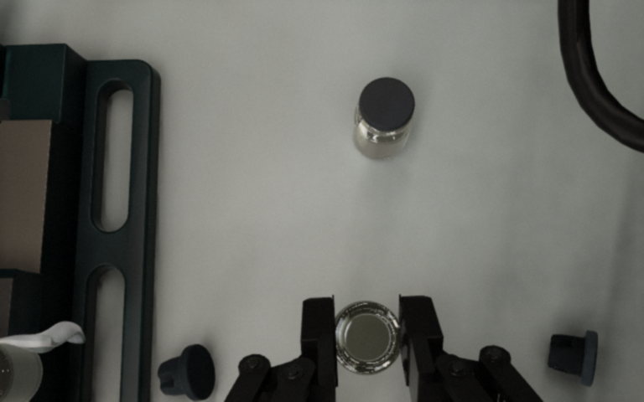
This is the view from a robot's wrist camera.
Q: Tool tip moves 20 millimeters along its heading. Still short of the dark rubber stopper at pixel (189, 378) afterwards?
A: no
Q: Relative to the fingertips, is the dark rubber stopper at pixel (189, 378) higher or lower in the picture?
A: In the picture, the dark rubber stopper at pixel (189, 378) appears lower than the fingertips.
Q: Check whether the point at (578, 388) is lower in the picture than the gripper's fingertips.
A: Yes.
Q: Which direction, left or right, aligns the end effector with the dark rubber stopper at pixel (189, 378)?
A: Left, as far as I can tell.
